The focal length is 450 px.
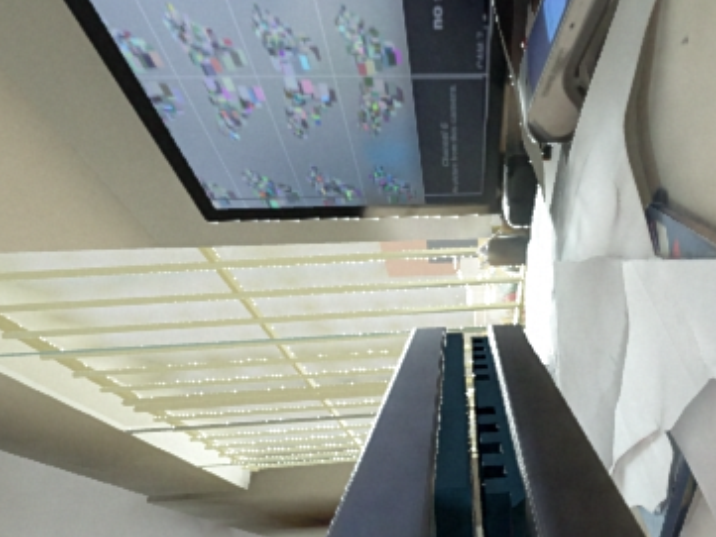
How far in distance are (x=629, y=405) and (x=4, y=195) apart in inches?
40.73

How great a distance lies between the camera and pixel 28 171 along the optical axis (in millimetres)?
934

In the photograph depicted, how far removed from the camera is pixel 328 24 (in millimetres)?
576

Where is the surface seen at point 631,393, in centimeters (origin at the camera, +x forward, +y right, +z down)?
(25.5, 18.8, 8.4)

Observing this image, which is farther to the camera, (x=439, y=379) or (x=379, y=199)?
(x=379, y=199)

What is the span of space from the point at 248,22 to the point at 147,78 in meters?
0.147

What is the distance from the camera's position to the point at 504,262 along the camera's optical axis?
31.37 inches

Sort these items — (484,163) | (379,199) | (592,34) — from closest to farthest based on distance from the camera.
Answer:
(592,34)
(484,163)
(379,199)

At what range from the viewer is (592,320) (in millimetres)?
316

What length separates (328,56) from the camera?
59.9 cm

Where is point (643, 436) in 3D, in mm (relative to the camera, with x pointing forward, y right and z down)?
(234, 186, 108)

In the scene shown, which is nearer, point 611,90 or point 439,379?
point 439,379

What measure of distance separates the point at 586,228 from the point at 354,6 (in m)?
0.355

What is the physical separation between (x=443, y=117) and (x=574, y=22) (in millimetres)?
272

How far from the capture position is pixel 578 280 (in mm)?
341

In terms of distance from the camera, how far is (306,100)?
0.643 meters

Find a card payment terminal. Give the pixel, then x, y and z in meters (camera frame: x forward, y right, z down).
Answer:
(550, 74), at (0.383, 0.172, -0.160)

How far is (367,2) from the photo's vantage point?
0.551 meters
